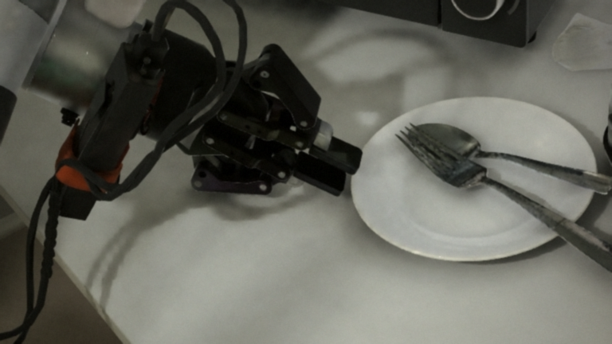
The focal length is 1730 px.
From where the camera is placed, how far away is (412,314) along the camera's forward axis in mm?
1138

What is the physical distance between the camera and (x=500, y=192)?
118.5cm

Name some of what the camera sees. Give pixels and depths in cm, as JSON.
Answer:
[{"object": "silver spoon", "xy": [457, 140], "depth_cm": 125.2}, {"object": "silver fork", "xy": [572, 233], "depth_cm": 114.4}]

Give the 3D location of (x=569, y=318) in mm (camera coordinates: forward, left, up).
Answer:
(1119, -171, -95)

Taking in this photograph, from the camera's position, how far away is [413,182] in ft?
4.041

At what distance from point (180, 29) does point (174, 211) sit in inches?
8.69

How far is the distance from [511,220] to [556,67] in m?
0.176

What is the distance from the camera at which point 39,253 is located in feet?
7.675

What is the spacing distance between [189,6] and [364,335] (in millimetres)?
256

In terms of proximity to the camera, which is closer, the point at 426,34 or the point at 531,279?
the point at 531,279

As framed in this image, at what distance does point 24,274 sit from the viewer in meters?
2.312

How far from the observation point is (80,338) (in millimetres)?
2208

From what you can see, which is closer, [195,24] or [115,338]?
[195,24]

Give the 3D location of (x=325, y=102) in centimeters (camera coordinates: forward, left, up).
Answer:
(131.7, -1.5, 5.3)

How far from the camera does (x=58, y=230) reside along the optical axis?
1.243 meters

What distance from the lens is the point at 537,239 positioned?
1.152m

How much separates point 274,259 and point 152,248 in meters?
0.090
